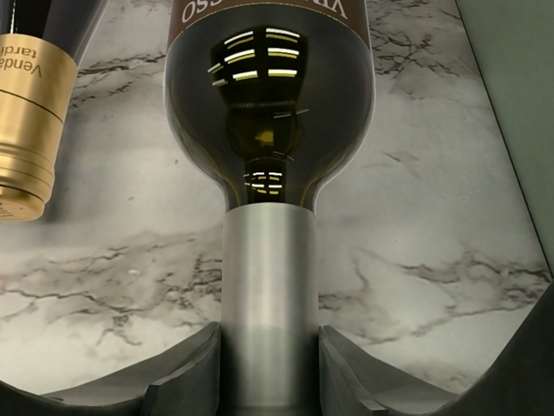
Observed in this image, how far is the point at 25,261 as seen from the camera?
17.4 cm

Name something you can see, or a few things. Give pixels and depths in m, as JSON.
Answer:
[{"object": "dark wine bottle", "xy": [263, 102], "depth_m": 0.121}]

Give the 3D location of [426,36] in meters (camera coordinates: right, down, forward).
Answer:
(0.076, -0.087, 0.216)

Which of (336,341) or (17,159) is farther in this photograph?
(17,159)

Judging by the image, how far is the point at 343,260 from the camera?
0.554 ft

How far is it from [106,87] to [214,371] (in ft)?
0.501

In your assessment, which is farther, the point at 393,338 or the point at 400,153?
the point at 400,153

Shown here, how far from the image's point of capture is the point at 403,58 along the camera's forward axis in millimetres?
211

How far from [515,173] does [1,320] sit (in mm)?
209

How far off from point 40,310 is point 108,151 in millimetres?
70

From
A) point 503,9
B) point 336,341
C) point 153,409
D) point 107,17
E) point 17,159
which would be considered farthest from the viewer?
point 107,17

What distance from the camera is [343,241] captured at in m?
0.172

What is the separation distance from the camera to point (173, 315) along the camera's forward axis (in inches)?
6.41

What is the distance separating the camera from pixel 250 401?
10.8 centimetres

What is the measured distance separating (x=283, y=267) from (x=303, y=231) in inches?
0.52

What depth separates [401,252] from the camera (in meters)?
0.169

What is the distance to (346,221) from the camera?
0.176 m

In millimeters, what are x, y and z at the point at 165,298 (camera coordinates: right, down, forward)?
(-41, 33, 166)
